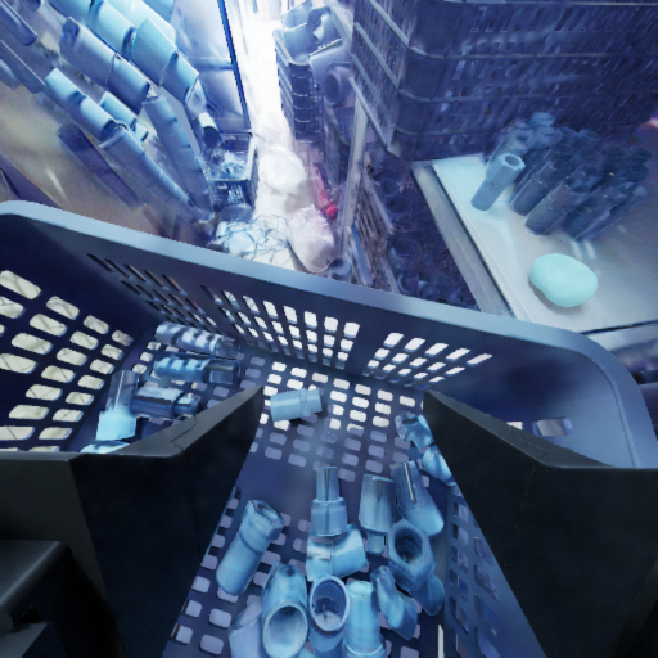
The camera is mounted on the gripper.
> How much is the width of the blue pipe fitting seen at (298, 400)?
Approximately 0.029 meters
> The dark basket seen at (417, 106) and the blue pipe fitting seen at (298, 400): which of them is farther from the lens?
The dark basket
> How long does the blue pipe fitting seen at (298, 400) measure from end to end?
Approximately 0.055 meters
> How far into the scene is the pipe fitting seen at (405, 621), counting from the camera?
Approximately 0.193 meters
